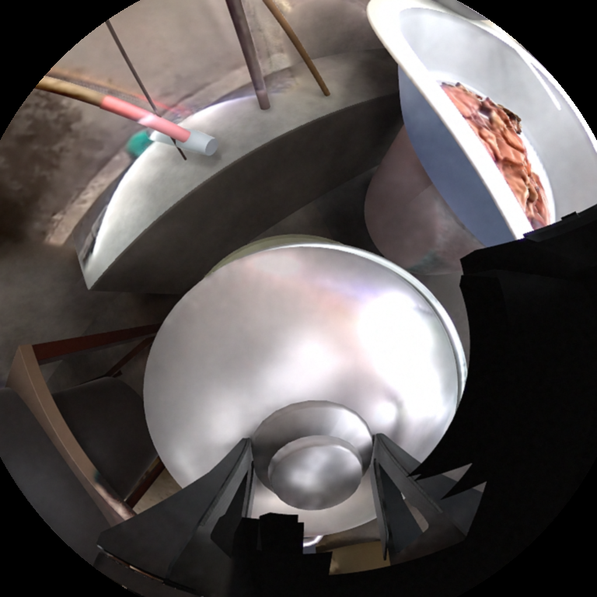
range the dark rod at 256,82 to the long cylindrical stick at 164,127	18.4 cm
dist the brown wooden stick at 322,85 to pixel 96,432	84.1 cm
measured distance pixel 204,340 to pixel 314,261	6.8 cm
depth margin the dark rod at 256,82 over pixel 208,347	18.2 cm
